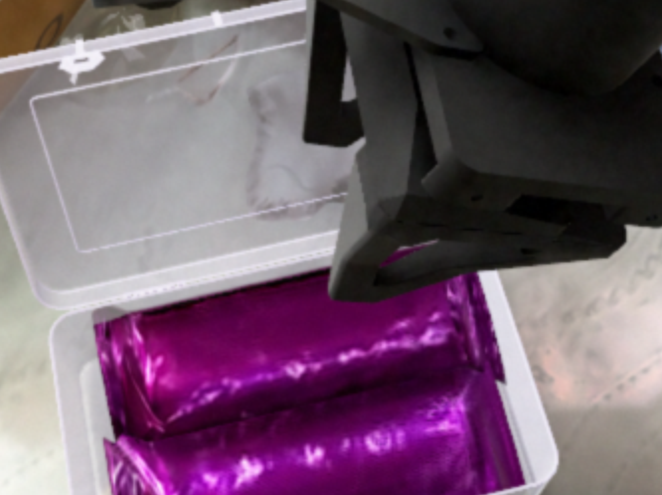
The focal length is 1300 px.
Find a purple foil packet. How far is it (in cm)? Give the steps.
Pixel: (199, 380)
Edges: (101, 376), (490, 313)
Span in the image = sqrt((490 - 101)**2 + (376 - 313)**2) = 394 px
Physical span ~ 13.9 cm
Distance = focal length * physical span / span in the image = 1300 * 13.9 / 394 = 45.9 cm
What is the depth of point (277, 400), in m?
0.444
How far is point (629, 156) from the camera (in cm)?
27.4
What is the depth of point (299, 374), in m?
0.445
